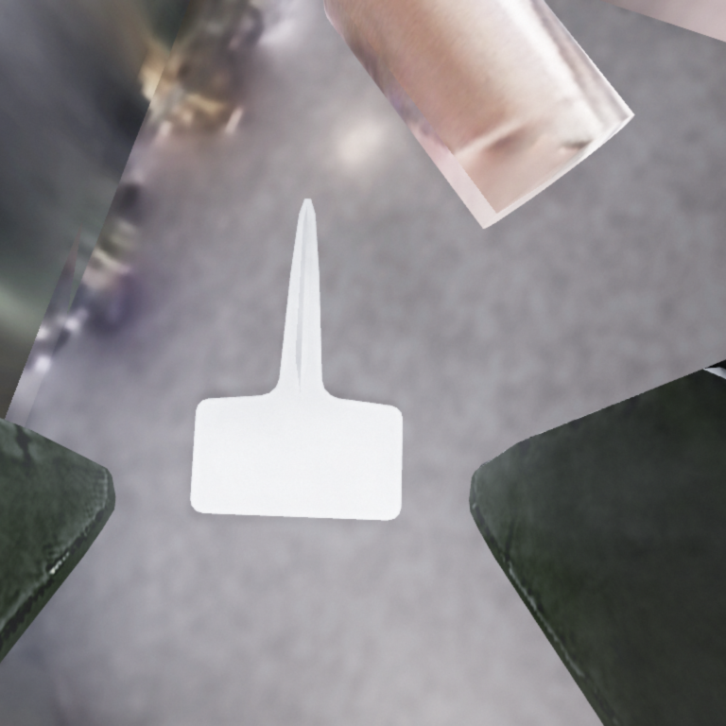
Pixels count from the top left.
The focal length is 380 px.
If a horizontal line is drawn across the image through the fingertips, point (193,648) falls below it.
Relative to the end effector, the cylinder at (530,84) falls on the right.
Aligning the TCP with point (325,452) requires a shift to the right.
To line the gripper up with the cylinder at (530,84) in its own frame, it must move 83 mm up.
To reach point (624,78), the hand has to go right.
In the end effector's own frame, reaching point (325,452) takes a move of 10 mm right, 12 mm down and 24 mm forward.
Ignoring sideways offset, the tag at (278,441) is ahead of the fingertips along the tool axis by 25 mm.
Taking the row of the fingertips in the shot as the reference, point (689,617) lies below it.
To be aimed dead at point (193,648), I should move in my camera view down.
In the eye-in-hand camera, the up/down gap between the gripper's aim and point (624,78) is 101 mm up.
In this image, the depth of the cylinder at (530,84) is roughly 86 mm.
